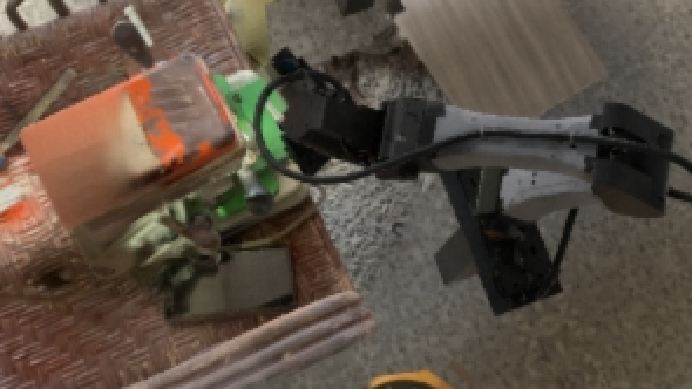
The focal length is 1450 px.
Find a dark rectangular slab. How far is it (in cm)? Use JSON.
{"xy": [277, 284], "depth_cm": 185.2}
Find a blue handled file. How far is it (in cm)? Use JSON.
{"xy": [48, 97], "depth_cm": 188.2}
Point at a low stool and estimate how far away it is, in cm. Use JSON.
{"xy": [467, 38], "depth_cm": 216.1}
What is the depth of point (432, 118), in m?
1.56
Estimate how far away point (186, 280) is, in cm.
184.2
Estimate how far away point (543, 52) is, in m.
2.17
